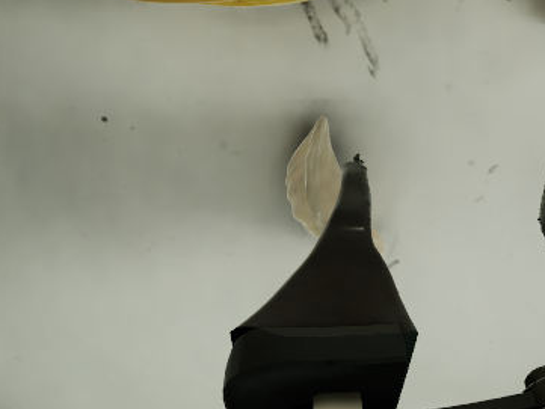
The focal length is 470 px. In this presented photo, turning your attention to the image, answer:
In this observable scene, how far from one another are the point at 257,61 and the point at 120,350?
179 millimetres

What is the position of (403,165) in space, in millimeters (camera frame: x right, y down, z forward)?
(51, -14, 175)

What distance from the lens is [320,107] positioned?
6.79 inches

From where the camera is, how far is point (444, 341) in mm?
206

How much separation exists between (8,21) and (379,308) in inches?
8.19

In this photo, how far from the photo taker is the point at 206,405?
25.4cm

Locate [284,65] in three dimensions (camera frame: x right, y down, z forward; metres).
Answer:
(0.004, -0.052, 0.168)

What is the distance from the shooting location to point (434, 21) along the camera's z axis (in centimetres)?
15.1

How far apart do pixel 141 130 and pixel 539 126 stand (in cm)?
16.3

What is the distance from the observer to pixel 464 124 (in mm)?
164

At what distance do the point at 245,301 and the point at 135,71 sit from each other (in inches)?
4.48

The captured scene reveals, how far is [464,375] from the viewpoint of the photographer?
0.213 meters

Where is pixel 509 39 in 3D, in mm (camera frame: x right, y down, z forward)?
(88, -58, 148)

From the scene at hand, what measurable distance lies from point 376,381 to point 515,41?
14.5 cm

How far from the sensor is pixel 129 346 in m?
0.246

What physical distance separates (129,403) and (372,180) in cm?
20.8

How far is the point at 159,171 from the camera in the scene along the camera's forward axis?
0.197 meters

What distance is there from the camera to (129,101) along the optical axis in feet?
0.612
